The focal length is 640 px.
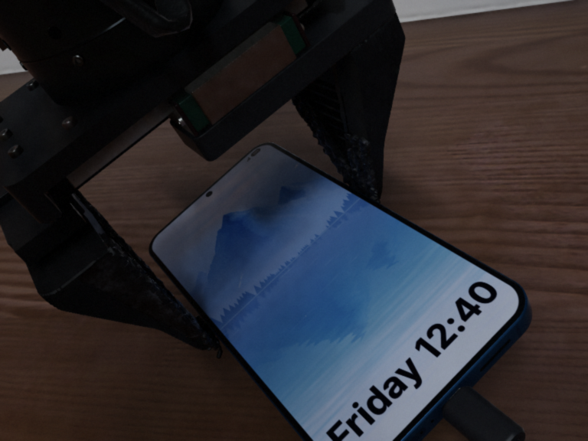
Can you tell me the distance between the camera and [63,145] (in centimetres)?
15.0

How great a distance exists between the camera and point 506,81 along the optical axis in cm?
42.0

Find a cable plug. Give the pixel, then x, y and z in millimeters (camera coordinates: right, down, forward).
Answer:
(463, 409), at (44, 49, 165)

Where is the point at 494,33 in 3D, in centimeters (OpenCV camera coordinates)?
(15.3, -14.3, 48.8)

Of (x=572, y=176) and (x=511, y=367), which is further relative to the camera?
(x=572, y=176)

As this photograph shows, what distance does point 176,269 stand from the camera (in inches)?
10.30

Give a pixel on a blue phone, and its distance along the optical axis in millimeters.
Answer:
(260, 260), 241 millimeters

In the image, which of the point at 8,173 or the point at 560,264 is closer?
the point at 8,173

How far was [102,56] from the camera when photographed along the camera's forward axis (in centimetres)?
15.3

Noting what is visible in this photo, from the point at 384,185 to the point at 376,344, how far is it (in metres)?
0.170

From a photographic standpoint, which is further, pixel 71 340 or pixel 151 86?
pixel 71 340

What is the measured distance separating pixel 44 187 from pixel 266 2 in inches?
2.80

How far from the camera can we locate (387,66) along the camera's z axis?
0.190 metres

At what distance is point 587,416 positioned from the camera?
0.212m

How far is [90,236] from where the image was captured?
0.564ft

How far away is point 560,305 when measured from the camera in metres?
0.254

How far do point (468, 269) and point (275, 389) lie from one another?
0.229 ft

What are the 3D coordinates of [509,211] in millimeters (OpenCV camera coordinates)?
(104, -4, 309)

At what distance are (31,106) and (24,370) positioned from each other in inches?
6.07
